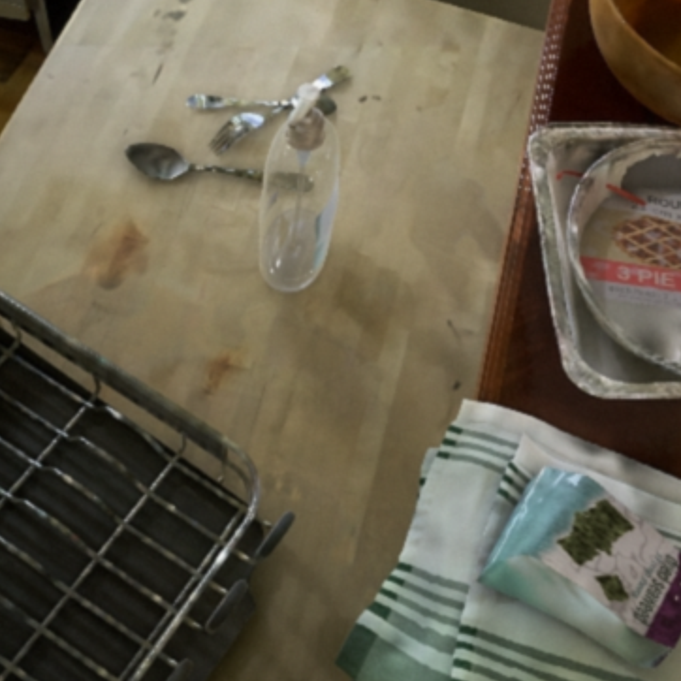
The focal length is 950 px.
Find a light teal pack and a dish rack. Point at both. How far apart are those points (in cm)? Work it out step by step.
Light teal pack: at (625, 589), depth: about 65.8 cm
Dish rack: at (89, 364), depth: about 80.5 cm
Difference across the image: about 45.2 cm
Depth difference = 80.5 - 65.8 = 14.7 cm
Straight-line distance = sqrt(difference across the image^2 + depth difference^2) = sqrt(45.2^2 + 14.7^2) = 47.5 cm
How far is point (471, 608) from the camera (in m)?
0.67
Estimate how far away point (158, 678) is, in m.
0.74
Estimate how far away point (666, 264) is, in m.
0.86
